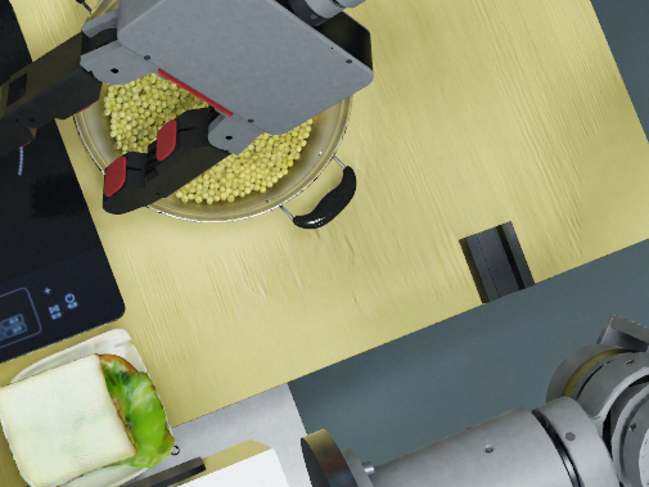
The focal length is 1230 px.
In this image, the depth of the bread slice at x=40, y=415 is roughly 119 cm.
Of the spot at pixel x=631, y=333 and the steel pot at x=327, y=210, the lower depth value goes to the spot at pixel x=631, y=333.
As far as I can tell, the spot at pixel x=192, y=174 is 106 cm from the camera.
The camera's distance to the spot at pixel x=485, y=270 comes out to 128 cm.
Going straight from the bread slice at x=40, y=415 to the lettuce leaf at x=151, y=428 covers 11 cm.
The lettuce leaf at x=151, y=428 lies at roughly 120 cm from the camera.
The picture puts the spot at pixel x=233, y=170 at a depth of 127 cm.
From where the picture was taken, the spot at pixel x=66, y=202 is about 121 cm away.
